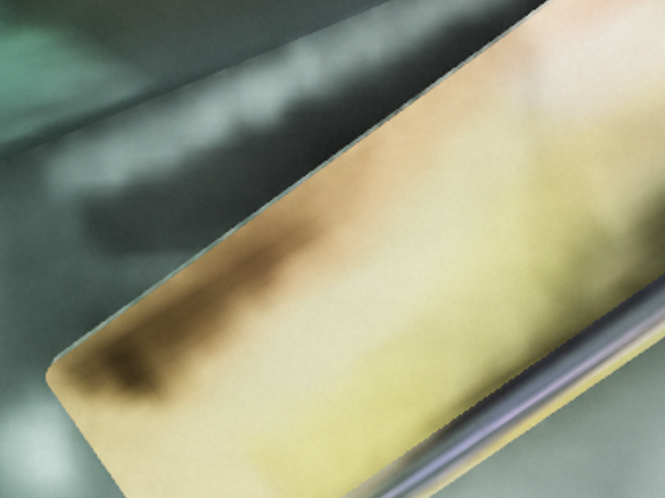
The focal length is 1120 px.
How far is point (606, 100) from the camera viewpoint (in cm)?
8.4

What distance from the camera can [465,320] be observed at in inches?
3.31

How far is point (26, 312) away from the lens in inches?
4.12

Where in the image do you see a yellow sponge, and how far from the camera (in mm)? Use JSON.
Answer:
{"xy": [465, 332], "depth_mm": 84}

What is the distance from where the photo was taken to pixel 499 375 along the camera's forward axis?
0.275 feet

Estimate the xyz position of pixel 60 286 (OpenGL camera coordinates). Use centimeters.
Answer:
(-2.4, -0.4, -10.4)

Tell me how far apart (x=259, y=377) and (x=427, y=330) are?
1.3 centimetres

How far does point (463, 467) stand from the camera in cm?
9.6

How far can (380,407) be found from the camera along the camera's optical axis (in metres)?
0.084

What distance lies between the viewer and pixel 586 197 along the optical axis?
0.084 m

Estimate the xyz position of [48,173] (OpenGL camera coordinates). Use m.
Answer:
(-0.025, 0.006, -0.105)

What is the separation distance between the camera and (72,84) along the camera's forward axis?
9.3 cm

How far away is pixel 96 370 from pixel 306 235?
19 millimetres
